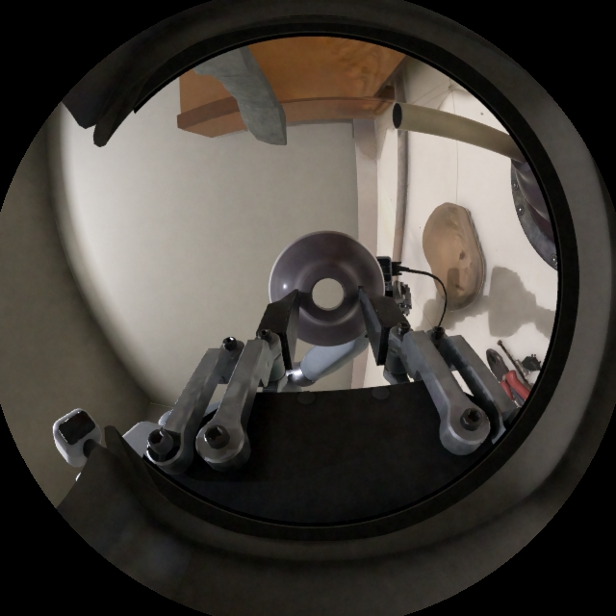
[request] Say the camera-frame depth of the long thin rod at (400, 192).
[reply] The z-distance from the camera to the long thin rod at (400, 192) is 610 millimetres.
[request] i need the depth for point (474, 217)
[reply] Measured from the camera, point (474, 217) is 319 millimetres away.
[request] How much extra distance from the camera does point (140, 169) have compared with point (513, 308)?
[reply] The camera's distance to point (140, 169) is greater than its distance to point (513, 308) by 620 millimetres.
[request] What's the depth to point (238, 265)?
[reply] In this image, the depth of point (238, 265) is roughly 1209 millimetres.
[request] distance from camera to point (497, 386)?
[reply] The depth of point (497, 386) is 39 millimetres.
